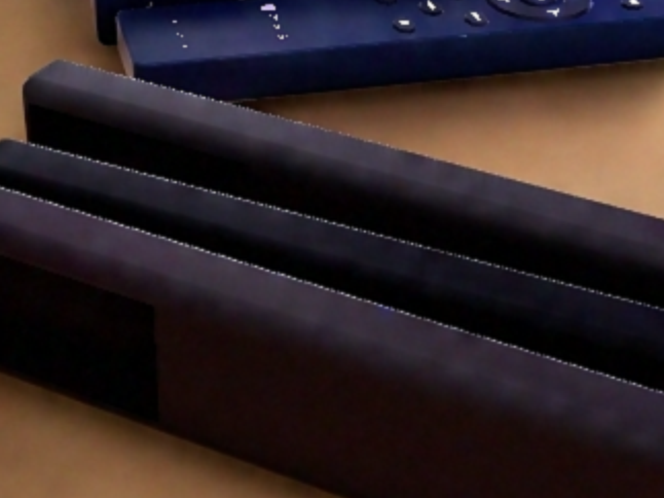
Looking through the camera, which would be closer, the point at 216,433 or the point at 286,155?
the point at 216,433

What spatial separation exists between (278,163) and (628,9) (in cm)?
14.9

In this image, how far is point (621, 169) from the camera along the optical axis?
0.360 m

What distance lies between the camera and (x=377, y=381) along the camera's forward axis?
0.791ft

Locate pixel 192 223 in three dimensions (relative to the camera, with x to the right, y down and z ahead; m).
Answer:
(-0.025, -0.005, 0.271)

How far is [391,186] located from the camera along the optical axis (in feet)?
0.937

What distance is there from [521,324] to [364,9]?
169mm

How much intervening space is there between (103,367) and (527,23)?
16.6cm

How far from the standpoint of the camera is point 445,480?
24.5cm

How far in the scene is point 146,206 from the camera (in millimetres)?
275

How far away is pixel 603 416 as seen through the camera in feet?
0.748

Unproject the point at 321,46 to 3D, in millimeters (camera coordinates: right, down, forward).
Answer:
(-3, -51, 380)

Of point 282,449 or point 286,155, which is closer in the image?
point 282,449

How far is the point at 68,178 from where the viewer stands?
0.283 meters

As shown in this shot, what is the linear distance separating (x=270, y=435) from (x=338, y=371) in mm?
22

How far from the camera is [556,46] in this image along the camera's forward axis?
15.61 inches

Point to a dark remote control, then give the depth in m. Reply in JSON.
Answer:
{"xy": [632, 492], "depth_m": 0.228}
